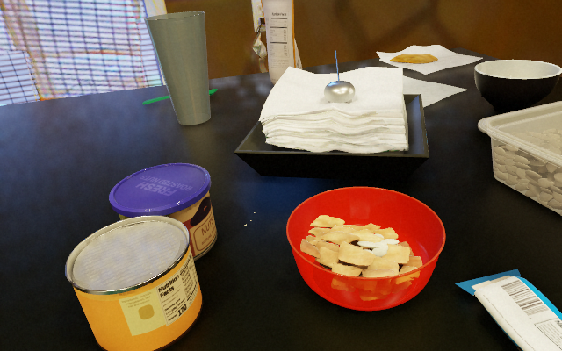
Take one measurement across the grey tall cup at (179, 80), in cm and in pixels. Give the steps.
Actual span ~ 18.7 cm
Edge pixels: (173, 13), (183, 124)
Span in the image = sqrt((183 - 173)**2 + (124 - 13)**2) = 111 px
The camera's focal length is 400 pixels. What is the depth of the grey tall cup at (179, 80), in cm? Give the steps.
Depth = focal length * actual span / span in the image = 400 * 18.7 / 111 = 67.4 cm
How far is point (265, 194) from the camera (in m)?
0.456
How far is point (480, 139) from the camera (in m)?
0.540
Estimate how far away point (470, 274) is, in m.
0.318
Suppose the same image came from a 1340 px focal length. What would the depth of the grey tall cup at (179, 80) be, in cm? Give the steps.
Depth = focal length * actual span / span in the image = 1340 * 18.7 / 111 = 225.7 cm
